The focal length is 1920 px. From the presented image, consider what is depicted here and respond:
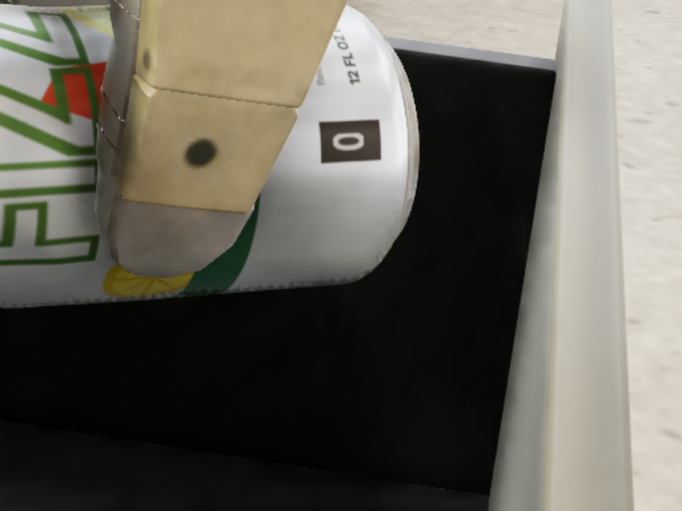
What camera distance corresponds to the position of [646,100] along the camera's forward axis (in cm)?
191.9

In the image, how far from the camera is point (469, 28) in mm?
2091

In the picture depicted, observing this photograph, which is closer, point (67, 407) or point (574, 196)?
point (574, 196)

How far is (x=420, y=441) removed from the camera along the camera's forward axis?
56.8 cm

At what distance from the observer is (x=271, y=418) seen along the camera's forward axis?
22.49 inches

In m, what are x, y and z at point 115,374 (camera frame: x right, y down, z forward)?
(-0.067, 0.036, 0.572)

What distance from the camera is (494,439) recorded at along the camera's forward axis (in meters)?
0.565

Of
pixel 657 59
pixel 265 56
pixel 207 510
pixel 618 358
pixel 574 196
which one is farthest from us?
pixel 657 59

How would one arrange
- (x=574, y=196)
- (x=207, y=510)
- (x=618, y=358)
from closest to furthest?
1. (x=618, y=358)
2. (x=574, y=196)
3. (x=207, y=510)

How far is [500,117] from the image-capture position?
52.8cm

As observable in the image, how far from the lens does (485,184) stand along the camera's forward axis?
21.08 inches

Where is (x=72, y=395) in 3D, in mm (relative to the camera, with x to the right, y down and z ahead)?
(-81, 42, 576)

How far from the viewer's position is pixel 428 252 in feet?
1.788

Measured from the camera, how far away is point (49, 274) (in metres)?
0.389

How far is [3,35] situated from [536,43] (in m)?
1.718

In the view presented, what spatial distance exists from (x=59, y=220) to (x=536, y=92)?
184mm

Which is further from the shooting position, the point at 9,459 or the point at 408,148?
the point at 9,459

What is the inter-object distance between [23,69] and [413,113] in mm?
88

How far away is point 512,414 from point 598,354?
149 mm

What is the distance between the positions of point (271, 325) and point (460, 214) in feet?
0.216

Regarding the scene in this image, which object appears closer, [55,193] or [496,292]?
[55,193]

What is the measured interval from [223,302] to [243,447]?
4.8cm

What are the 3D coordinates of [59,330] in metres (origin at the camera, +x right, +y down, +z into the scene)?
(-0.083, 0.022, 0.569)
